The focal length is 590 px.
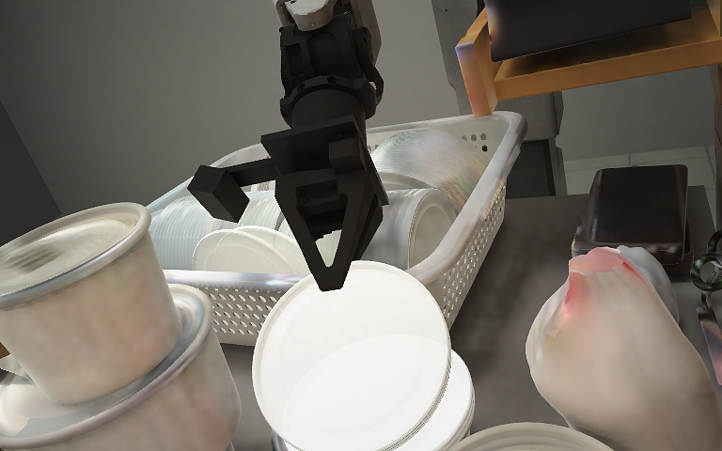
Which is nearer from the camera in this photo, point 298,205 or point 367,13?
point 298,205

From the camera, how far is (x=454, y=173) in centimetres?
57.8

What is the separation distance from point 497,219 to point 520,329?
0.560ft

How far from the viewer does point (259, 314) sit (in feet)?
1.779

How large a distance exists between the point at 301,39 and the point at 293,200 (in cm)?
15.0

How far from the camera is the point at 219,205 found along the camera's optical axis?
438mm

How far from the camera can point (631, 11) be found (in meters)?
0.424

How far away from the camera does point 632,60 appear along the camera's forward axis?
457 mm

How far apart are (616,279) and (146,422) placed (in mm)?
261

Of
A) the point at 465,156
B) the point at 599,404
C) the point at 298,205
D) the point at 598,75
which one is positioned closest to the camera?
the point at 599,404

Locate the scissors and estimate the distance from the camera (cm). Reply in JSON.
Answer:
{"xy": [708, 319], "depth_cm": 46.2}

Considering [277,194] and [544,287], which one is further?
[544,287]

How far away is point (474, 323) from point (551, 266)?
111mm

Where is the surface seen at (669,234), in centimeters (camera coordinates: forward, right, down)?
(52.3, 27.6, 0.8)

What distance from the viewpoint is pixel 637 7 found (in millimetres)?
422

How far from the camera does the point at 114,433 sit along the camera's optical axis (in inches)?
12.47

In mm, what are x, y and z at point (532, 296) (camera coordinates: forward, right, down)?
(555, 163, 67)

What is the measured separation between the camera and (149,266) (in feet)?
1.095
